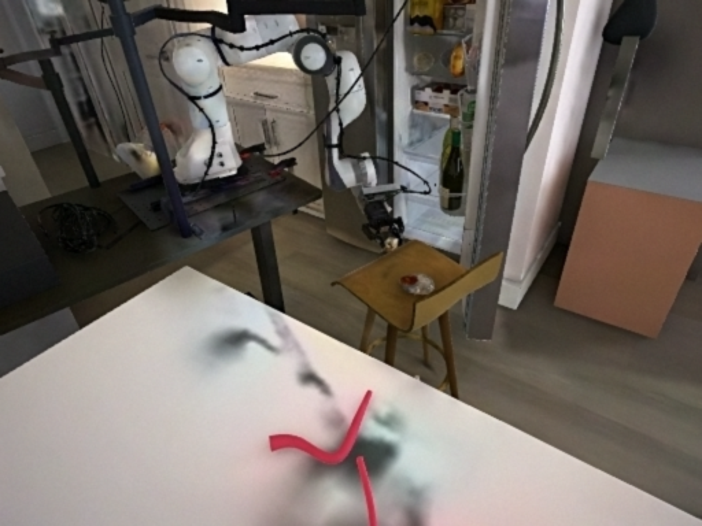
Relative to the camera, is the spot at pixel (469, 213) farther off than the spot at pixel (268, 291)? No
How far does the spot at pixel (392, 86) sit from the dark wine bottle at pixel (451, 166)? ~70cm
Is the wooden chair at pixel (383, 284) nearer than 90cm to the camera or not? No
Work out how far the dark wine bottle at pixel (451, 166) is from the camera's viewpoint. About 157cm.
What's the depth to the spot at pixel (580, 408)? Its depth is about 169cm.
